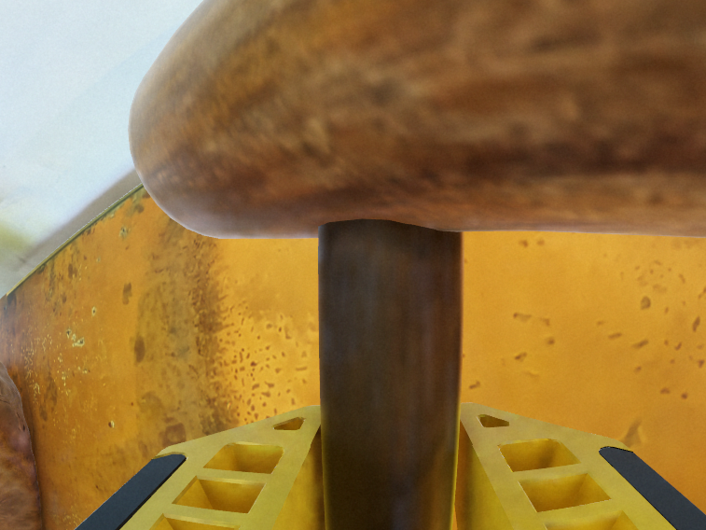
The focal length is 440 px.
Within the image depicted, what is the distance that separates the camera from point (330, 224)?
69 millimetres

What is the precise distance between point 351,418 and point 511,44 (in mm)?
58

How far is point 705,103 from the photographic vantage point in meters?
0.022

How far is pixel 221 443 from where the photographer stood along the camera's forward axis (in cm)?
7.0

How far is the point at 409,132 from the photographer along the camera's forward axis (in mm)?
42

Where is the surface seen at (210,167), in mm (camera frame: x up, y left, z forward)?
(16, 24, 70)

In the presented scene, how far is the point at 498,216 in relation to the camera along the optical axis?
0.049 metres

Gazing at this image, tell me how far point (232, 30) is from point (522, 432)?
7.7 centimetres

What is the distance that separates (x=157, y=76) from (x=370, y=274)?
0.056m

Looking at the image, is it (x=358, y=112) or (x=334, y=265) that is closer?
(x=358, y=112)

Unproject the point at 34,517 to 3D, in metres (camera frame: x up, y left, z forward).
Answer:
(-0.317, 0.416, 0.393)

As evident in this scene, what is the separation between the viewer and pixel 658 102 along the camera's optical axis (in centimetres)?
2.4

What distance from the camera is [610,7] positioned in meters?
0.022

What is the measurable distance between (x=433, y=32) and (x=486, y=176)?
1.6 centimetres

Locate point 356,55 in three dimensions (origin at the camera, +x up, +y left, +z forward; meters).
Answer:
(0.020, 0.000, 0.039)

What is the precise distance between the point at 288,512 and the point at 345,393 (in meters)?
0.021

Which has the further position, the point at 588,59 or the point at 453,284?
the point at 453,284

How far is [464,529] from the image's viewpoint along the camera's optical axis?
2.77 inches

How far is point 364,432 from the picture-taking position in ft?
0.214

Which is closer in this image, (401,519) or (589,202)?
(589,202)

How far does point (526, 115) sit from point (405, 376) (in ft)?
0.137
